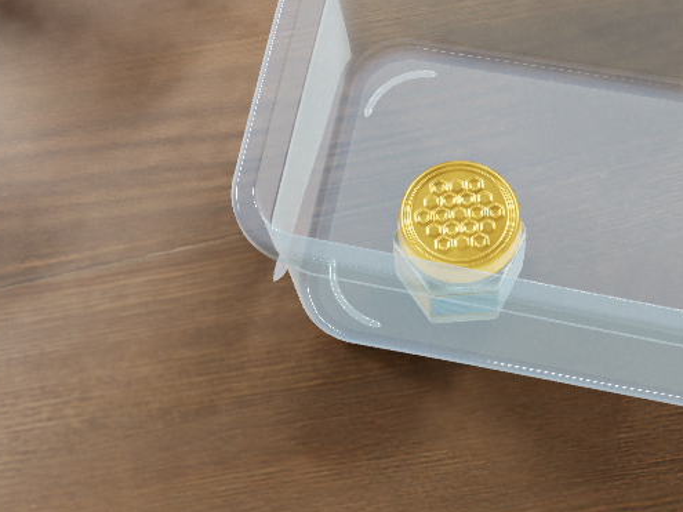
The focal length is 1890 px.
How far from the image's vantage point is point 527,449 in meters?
0.63

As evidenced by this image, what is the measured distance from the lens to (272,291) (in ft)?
2.15

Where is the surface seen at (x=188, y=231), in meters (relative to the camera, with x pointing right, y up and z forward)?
(-0.054, 0.009, 0.666)

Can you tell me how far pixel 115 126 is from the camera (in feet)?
2.24

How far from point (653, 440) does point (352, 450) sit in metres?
0.10

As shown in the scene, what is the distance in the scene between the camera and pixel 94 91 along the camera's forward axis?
27.10 inches

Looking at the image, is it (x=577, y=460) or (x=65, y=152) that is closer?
(x=577, y=460)

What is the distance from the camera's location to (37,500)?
63.3cm

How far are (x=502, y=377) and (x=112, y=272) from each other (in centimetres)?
14.1

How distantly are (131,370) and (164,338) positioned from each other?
1.6 centimetres

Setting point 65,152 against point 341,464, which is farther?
point 65,152

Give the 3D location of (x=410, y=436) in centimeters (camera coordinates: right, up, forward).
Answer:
(2.3, -6.0, 63.4)

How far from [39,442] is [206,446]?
0.06m

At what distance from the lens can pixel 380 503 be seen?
0.63 meters

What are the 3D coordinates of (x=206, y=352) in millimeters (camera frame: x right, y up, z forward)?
(-46, -33, 649)

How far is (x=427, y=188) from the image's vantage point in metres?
0.61

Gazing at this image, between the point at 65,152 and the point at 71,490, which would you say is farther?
the point at 65,152

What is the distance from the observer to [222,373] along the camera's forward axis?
0.65 m

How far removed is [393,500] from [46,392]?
0.410 ft

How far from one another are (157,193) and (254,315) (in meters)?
0.06

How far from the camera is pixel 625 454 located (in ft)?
2.06
